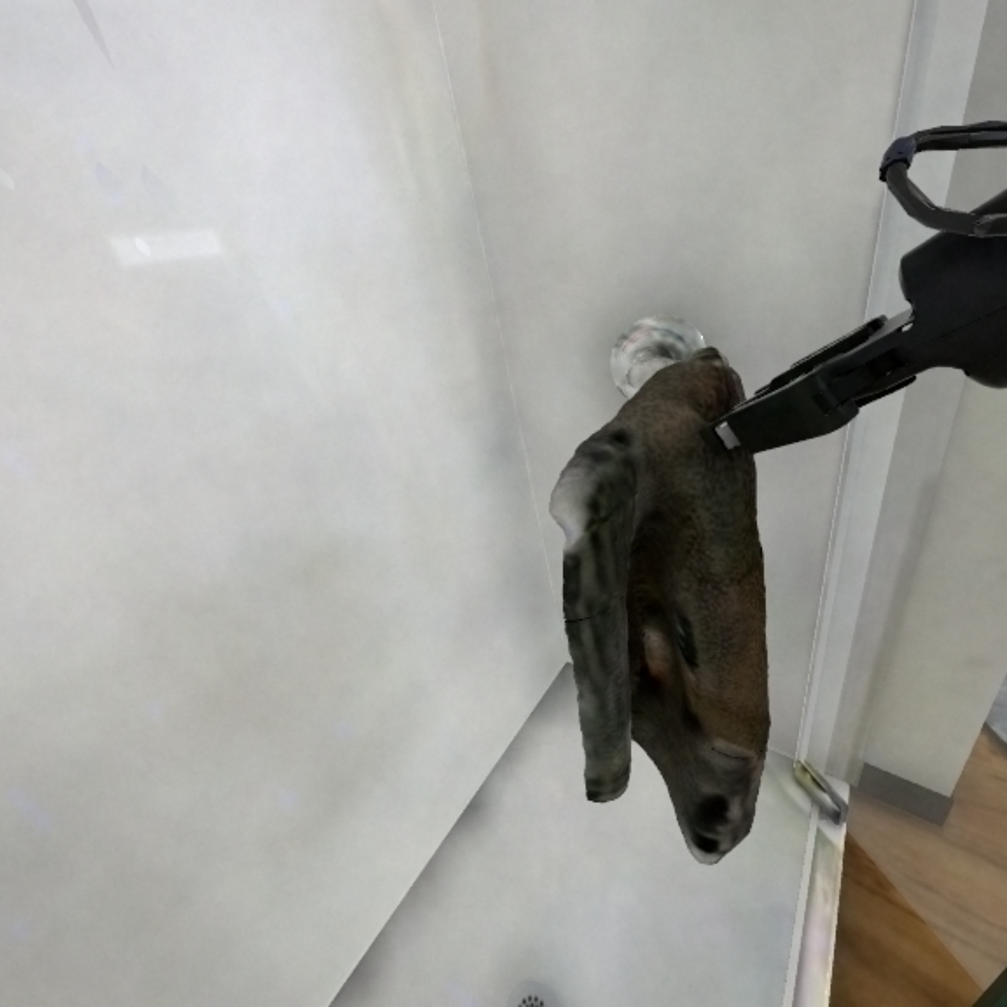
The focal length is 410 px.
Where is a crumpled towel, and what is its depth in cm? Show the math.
Pixel: (682, 546)
Edges: (562, 618), (765, 601)
Size in pixels = sqrt((765 - 562)^2 + (618 - 601)^2) = 204 px
Real size: about 14.5 cm
Depth = focal length * real size / size in pixels = 410 * 14.5 / 204 = 29.1 cm
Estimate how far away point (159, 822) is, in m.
0.59
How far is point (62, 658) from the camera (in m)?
0.49
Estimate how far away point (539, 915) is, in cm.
89.7
